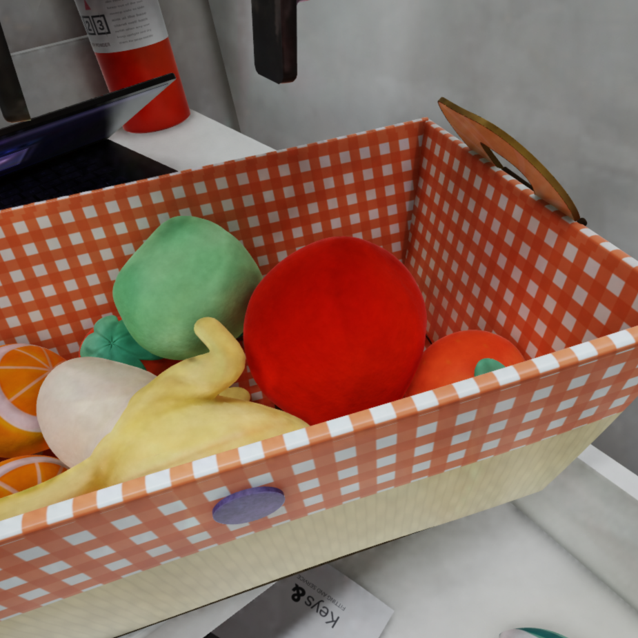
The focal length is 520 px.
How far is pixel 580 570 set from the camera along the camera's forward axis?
0.330m

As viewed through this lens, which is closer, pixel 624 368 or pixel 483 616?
pixel 624 368

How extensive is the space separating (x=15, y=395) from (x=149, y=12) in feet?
1.651

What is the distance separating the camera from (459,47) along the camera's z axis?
371 millimetres

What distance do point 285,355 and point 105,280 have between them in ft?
0.419

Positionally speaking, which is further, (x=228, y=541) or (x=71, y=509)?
(x=228, y=541)

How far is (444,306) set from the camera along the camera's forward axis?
0.258 metres

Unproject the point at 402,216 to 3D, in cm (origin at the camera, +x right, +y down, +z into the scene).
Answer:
(4.6, -5.7, 28.5)

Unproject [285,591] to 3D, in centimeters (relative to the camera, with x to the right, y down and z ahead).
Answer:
(-2.2, 17.9, 34.3)

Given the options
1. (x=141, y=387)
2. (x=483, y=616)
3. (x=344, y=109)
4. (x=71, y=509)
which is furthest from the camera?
(x=344, y=109)

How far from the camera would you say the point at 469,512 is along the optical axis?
0.648 ft

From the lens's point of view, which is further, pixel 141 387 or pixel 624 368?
pixel 141 387

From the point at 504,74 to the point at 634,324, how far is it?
0.266 m

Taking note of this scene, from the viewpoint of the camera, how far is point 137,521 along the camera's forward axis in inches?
4.80

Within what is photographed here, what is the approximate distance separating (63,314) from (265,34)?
167mm

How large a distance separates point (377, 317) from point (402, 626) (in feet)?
0.783

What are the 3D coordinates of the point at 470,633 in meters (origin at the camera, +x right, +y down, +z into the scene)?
(0.091, 0.189, 0.312)

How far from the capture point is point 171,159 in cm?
54.4

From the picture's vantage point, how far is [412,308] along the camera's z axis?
18.9 centimetres

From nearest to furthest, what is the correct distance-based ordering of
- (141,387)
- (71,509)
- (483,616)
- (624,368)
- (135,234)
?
(71,509) → (624,368) → (141,387) → (135,234) → (483,616)

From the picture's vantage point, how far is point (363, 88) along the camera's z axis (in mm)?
481

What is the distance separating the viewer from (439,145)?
0.251 metres

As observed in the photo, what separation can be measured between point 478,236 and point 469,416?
0.116m
